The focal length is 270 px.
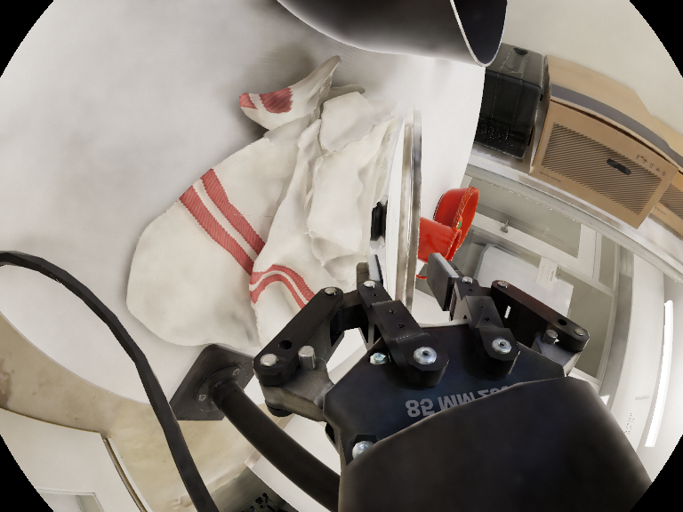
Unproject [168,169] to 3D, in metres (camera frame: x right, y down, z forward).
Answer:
(-0.089, -0.044, 0.111)

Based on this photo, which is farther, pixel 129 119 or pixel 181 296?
pixel 181 296

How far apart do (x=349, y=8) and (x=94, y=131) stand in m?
0.126

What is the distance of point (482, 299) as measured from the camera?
0.323 ft

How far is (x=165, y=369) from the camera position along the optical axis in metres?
0.152

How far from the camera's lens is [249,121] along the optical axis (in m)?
0.137

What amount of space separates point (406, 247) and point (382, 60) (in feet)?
0.614

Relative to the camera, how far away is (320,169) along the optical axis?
0.160 m

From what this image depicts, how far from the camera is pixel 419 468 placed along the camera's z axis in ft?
0.105

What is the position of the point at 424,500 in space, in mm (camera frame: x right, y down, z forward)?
(12, 37, 26)

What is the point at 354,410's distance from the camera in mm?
63

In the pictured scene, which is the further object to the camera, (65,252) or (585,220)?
(585,220)

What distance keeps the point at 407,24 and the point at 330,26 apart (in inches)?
1.75

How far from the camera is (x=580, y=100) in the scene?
50.6 centimetres

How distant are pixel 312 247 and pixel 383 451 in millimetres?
170

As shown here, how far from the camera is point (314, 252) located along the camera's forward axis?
0.200 metres
